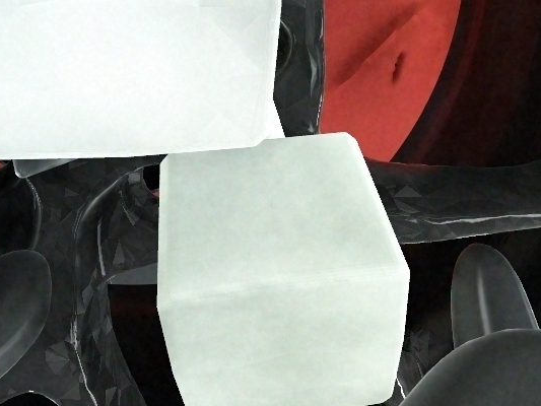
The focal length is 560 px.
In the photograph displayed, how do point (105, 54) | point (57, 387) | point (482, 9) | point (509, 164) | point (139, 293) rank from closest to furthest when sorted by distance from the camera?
point (105, 54) < point (57, 387) < point (509, 164) < point (482, 9) < point (139, 293)

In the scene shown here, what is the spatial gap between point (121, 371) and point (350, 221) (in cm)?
16.2

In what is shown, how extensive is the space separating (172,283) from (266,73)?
0.04m

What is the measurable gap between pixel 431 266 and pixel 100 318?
0.16 metres

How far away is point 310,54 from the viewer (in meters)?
0.20

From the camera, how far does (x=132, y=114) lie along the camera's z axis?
7.6cm

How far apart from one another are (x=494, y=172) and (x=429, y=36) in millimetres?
848

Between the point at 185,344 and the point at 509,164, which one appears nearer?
the point at 185,344

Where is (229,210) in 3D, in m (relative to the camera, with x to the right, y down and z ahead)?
(-0.007, 0.001, 0.101)

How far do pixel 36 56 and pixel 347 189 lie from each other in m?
0.06

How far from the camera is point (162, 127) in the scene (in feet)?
0.26

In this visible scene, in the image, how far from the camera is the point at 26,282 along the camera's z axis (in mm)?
115

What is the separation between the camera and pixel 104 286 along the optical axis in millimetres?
230

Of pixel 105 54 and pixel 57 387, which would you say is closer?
pixel 105 54

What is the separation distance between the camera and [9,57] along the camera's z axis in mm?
69

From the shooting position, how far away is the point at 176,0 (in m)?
0.07

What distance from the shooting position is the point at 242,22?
0.07 meters

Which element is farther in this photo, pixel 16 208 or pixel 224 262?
pixel 16 208

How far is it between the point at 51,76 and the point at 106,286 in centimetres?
17.6

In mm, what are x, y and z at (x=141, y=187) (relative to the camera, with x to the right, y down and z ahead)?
(-52, -6, 230)

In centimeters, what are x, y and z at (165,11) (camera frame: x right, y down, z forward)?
(-1.3, -2.4, 7.0)

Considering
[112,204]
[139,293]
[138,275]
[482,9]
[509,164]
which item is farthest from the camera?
[138,275]

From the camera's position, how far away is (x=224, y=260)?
9.2 centimetres
